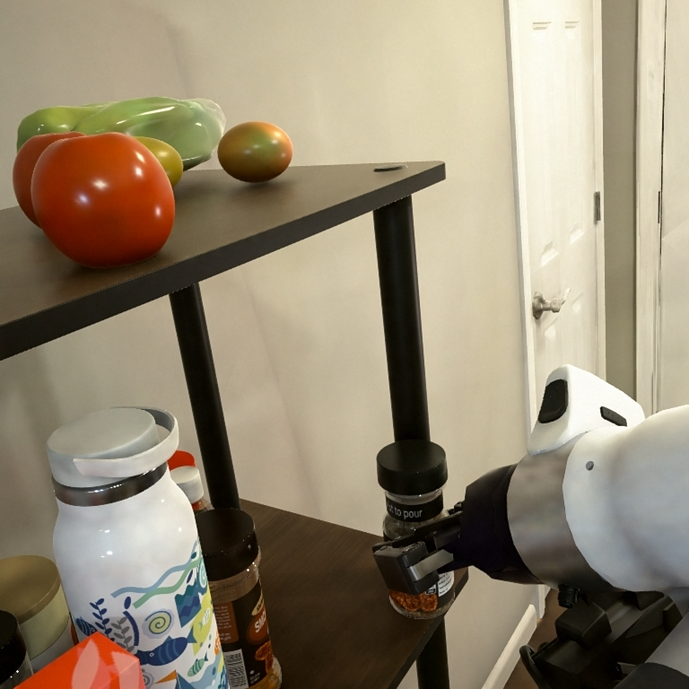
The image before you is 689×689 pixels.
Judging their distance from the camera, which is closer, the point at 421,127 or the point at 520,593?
the point at 421,127

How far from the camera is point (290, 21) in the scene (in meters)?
1.012

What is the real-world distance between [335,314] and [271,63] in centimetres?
38.2

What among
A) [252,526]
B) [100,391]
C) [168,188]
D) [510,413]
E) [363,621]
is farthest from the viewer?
[510,413]

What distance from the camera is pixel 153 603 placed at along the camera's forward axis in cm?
39.3

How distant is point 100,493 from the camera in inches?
14.74

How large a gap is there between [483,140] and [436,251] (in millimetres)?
314

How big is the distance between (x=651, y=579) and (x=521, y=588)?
177.9 centimetres

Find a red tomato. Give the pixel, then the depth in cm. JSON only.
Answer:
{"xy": [122, 207], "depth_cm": 30.0}

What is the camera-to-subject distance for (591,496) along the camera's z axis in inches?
14.52

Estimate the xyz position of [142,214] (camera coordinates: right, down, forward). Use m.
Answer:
(-0.084, -0.054, 0.306)

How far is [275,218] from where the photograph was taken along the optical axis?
15.49 inches

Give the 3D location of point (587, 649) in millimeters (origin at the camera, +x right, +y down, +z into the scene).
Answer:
(135, 169, 410)

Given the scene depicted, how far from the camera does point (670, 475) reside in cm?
32.6

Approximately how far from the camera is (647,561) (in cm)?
34.9

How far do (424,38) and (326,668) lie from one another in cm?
112.0

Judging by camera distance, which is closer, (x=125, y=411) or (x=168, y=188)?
(x=168, y=188)

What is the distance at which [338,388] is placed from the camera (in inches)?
46.64
